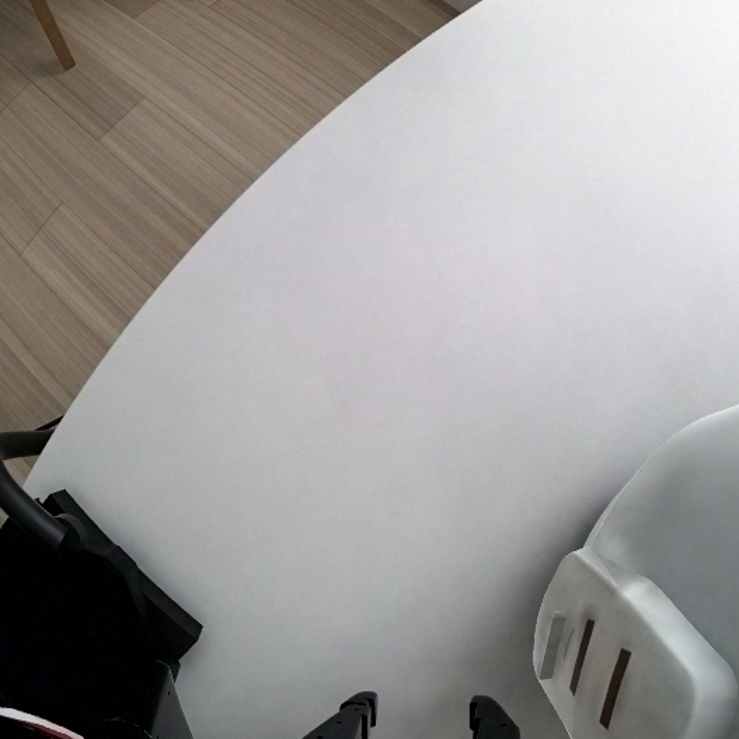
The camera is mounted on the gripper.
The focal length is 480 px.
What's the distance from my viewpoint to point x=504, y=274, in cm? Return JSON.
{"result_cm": 20.2}

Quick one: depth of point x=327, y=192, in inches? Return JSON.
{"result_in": 7.6}

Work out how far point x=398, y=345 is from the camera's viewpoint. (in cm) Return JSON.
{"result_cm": 19.1}

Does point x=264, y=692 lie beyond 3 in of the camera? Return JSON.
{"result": true}

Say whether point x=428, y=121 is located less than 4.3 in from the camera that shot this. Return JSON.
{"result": false}

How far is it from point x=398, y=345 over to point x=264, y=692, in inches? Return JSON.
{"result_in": 6.3}

